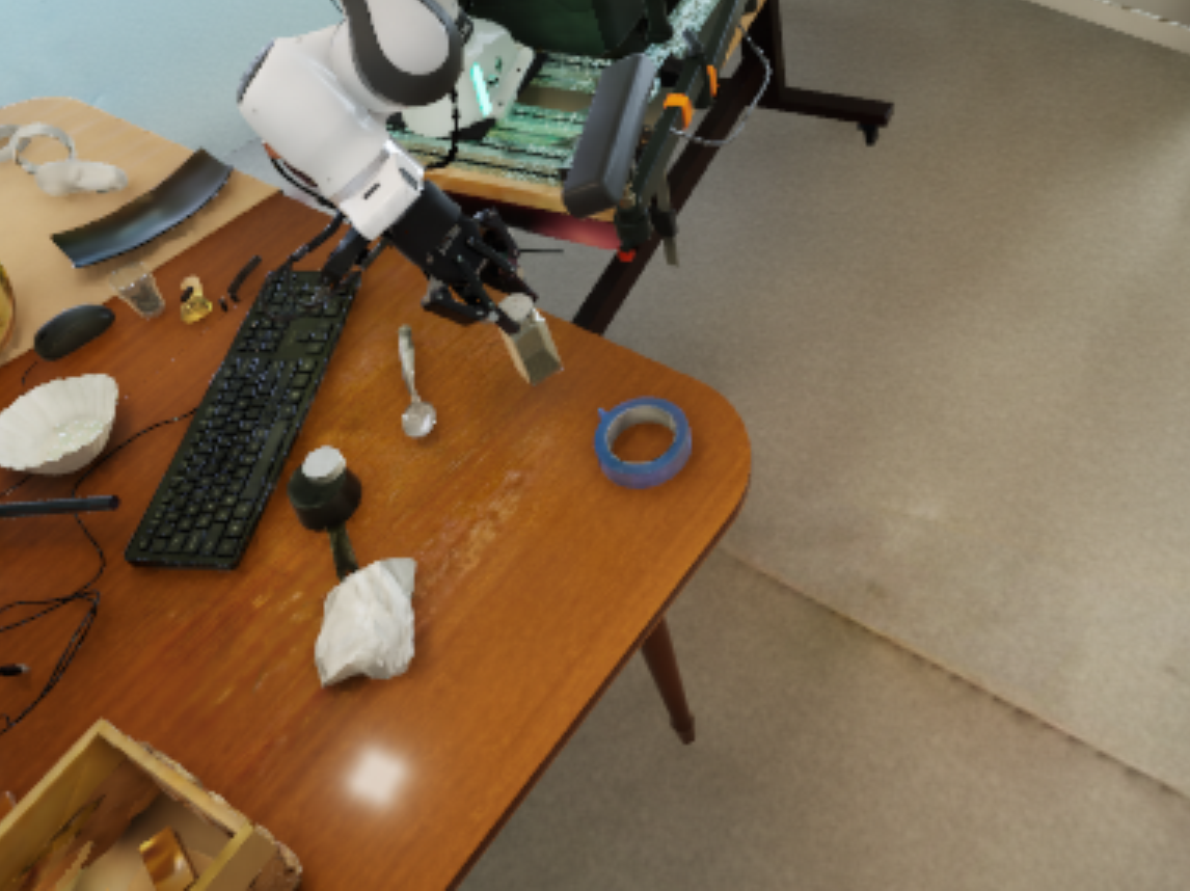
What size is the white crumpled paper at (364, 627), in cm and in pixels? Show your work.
True size: about 10.9 cm
Opposite edges: (364, 567), (364, 676)
Apparent size = 676 - 567 = 109 px
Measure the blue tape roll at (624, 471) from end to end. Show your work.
True size: about 10.5 cm
Opposite edges: (595, 454), (688, 431)
Apparent size = sqrt((688 - 595)^2 + (454 - 431)^2) = 96 px
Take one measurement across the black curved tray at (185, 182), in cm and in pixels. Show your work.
True size: about 25.5 cm
Opposite edges: (68, 256), (226, 165)
Apparent size = sqrt((226 - 68)^2 + (256 - 165)^2) = 182 px
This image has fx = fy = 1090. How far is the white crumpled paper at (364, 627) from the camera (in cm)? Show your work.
Depth = focal length * true size / apparent size = 1090 * 10.9 / 109 = 109.0 cm
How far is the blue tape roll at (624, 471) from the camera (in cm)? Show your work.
Depth = focal length * true size / apparent size = 1090 * 10.5 / 96 = 119.2 cm
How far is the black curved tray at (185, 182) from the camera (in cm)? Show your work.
Depth = focal length * true size / apparent size = 1090 * 25.5 / 182 = 152.7 cm
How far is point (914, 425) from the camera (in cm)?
214.4
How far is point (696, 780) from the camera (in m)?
1.746
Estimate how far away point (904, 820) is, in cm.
166.6
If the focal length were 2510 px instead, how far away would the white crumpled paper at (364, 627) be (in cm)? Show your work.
Depth = focal length * true size / apparent size = 2510 * 10.9 / 109 = 251.0 cm
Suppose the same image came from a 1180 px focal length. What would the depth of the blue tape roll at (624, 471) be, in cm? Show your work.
Depth = focal length * true size / apparent size = 1180 * 10.5 / 96 = 129.1 cm
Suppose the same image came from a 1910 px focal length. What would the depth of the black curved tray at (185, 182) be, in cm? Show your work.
Depth = focal length * true size / apparent size = 1910 * 25.5 / 182 = 267.6 cm
